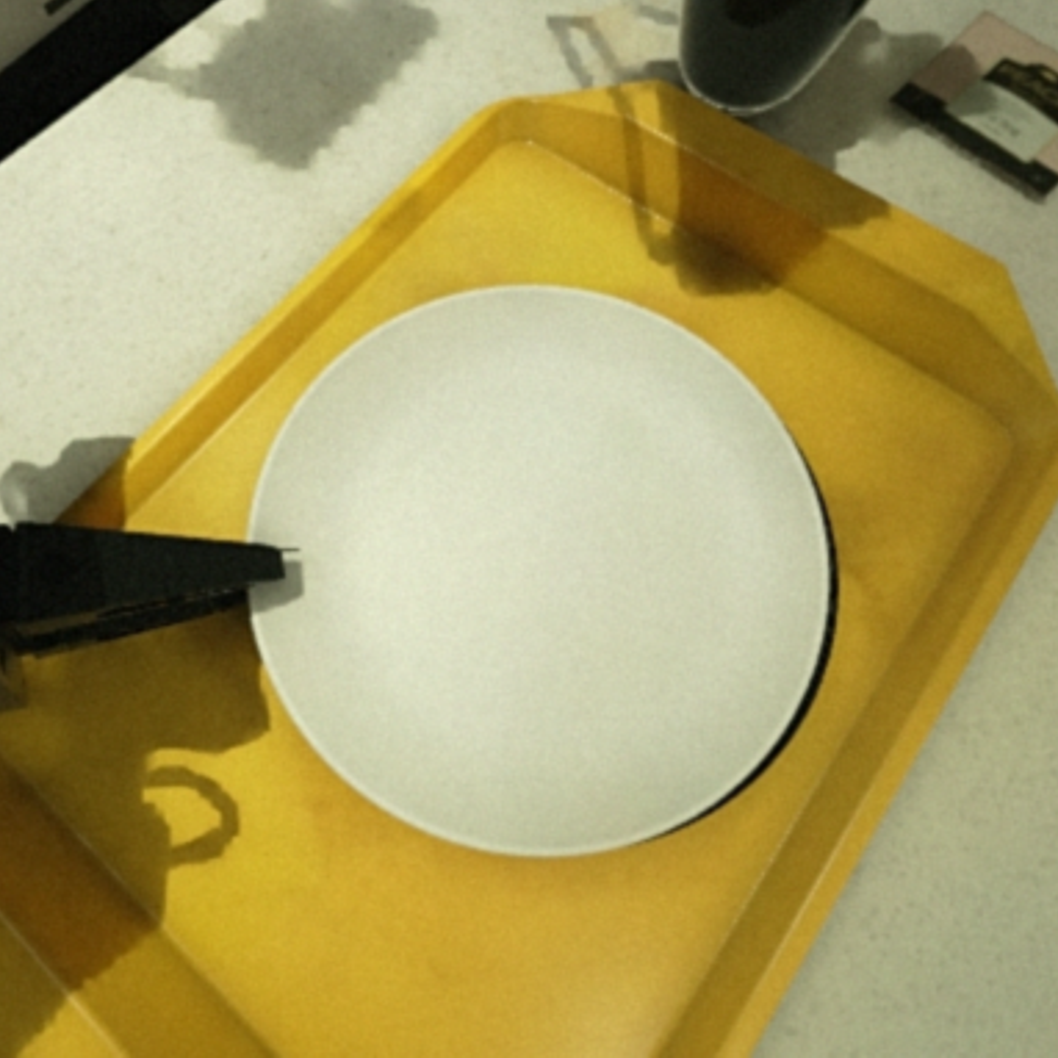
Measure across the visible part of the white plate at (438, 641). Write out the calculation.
Physical span ≈ 20.3 cm
Edges: (537, 285), (537, 855)
Span in the image = 855 - 285 = 570 px
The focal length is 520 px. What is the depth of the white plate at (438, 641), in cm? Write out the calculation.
Depth = focal length · physical span / span in the image = 520 · 20.3 / 570 = 18.5 cm
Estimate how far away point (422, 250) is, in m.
0.247
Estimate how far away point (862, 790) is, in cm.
17.6
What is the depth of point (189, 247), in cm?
25.4
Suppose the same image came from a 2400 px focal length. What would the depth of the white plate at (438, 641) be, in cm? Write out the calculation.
Depth = focal length · physical span / span in the image = 2400 · 20.3 / 570 = 85.5 cm
